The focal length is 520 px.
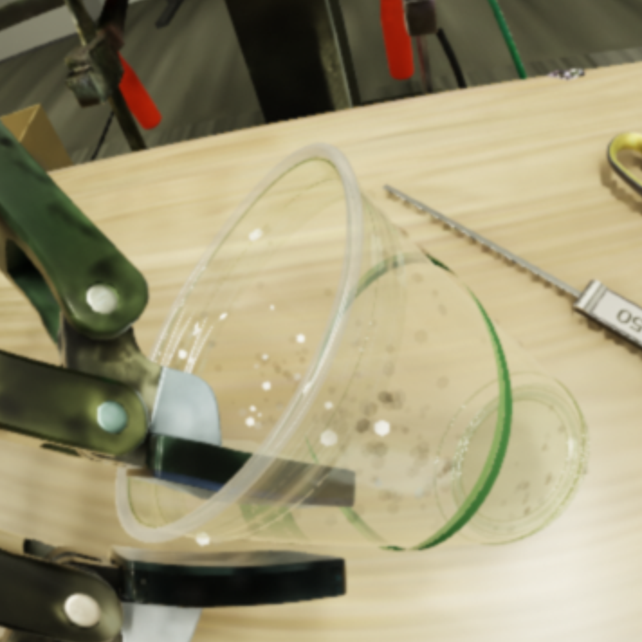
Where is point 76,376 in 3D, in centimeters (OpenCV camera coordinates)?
(-3.5, 1.0, 7.0)

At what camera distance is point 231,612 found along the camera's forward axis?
15.9cm

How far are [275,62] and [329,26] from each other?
0.063 m

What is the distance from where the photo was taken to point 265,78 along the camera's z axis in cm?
45.0

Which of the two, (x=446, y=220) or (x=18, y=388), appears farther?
(x=446, y=220)

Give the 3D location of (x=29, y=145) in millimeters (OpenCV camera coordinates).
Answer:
(-571, -317, 852)

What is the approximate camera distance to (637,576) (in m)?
0.136

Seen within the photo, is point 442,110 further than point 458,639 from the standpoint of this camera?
Yes

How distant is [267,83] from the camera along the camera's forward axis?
1.493ft

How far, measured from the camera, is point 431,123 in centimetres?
28.8

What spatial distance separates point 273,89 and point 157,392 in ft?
1.464

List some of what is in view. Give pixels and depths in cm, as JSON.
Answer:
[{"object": "clear plastic cup", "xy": [282, 321], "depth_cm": 15.4}]

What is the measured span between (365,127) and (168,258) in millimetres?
143

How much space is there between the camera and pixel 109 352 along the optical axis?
0.258 feet

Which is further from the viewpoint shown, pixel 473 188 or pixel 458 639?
pixel 473 188

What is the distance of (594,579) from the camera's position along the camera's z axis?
0.140m

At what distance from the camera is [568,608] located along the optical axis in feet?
0.451
